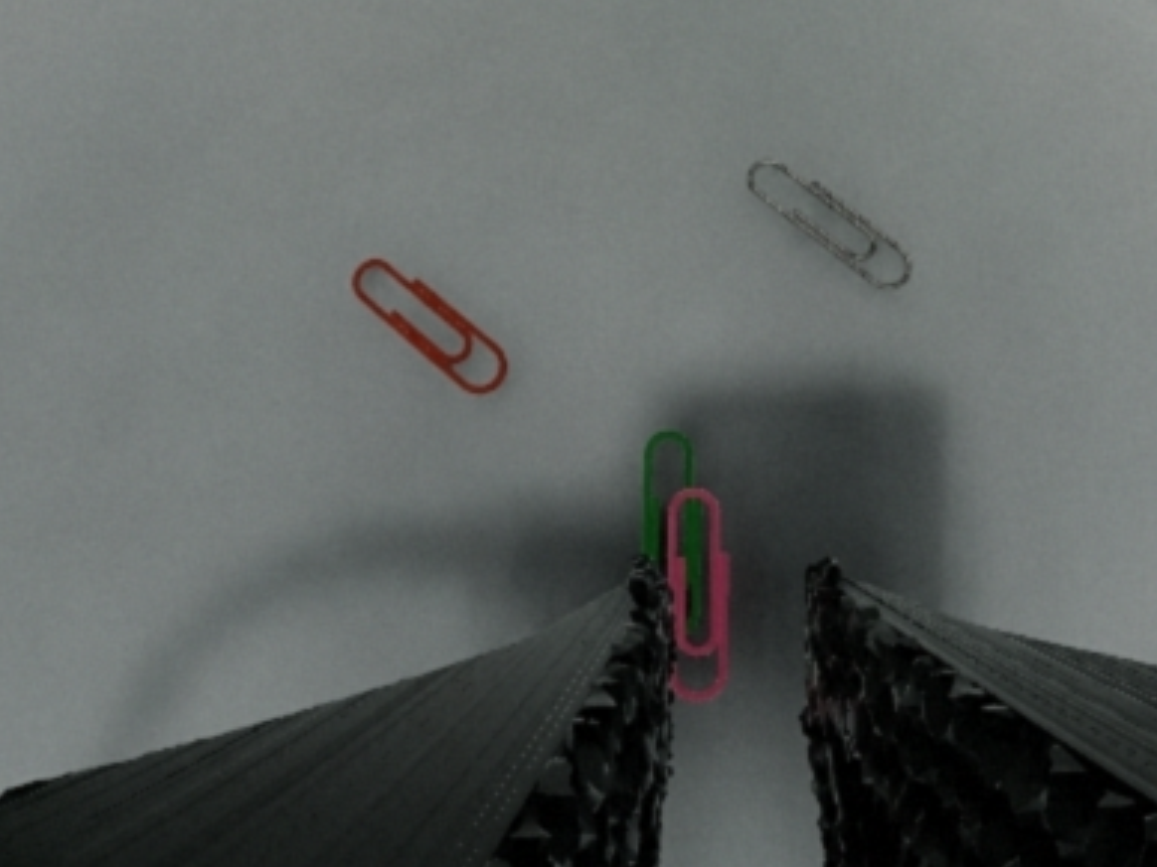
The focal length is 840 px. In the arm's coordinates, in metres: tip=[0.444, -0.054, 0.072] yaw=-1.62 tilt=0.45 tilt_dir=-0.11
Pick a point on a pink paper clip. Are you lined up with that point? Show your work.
Pink paper clip: pixel (693, 650)
Where the gripper would land: (726, 611)
Error right in the image ≈ -0.005 m
Error up in the image ≈ -0.005 m
Image right, in the arm's axes = (cos(yaw), sin(yaw)) = (cos(-1.62), sin(-1.62)) = (-0.049, -0.999)
Image up, in the arm's axes = (-sin(yaw), cos(yaw)) = (0.999, -0.049)
Move = error right * image right + error up * image up = -0.005 * (-0.049, -0.999) + (-0.005) * (0.999, -0.049) = (-0.005, 0.005) m
Goal = tip + move = (0.444, -0.054) + (-0.005, 0.005) = (0.439, -0.049) m
Distance to move = sqrt((-0.005)^2 + 0.005^2) = 0.007 m
Lined up (within 0.02 m)? 0.007 < 0.02, so yes
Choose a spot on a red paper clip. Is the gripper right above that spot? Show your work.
Red paper clip: pixel (395, 317)
Where the gripper would land: (726, 611)
Error right in the image ≈ -0.046 m
Error up in the image ≈ 0.040 m
Image right, in the arm's axes = (cos(yaw), sin(yaw)) = (cos(-1.62), sin(-1.62)) = (-0.049, -0.999)
Image up, in the arm's axes = (-sin(yaw), cos(yaw)) = (0.999, -0.049)
Move = error right * image right + error up * image up = -0.046 * (-0.049, -0.999) + 0.040 * (0.999, -0.049) = (0.042, 0.044) m
Goal = tip + move = (0.444, -0.054) + (0.042, 0.044) = (0.486, -0.010) m
Distance to move = sqrt(0.042^2 + 0.044^2) = 0.061 m
Lined up (within 0.02 m)? 0.061 >= 0.02, so no
